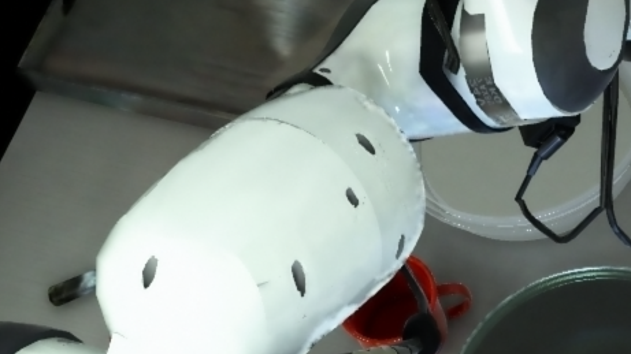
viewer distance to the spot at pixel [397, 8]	95.7 centimetres
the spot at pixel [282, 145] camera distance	70.9 centimetres
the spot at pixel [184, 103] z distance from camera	161.7 centimetres
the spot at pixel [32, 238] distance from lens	159.1 centimetres
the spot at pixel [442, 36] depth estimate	91.8 centimetres
